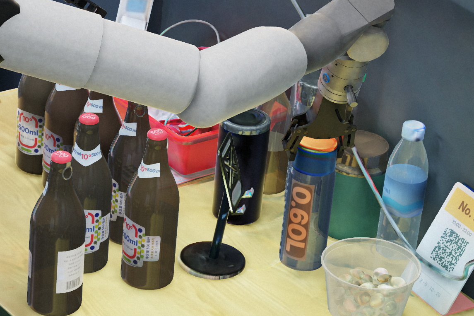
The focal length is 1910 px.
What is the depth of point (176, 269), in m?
2.744
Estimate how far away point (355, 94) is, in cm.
256.3
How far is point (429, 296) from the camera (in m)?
2.721
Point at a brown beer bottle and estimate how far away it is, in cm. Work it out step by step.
Location: (62, 284)
Edges: (29, 236), (85, 240)
Size in pixels = sqrt((85 - 29)^2 + (240 - 236)^2) = 56 px
Physical size: about 7.5 cm
Distance from the camera = focal length * physical size / size in pixels = 1910 * 7.5 / 56 = 255.8 cm
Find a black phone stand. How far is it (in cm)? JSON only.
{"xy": [198, 262], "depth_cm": 275.1}
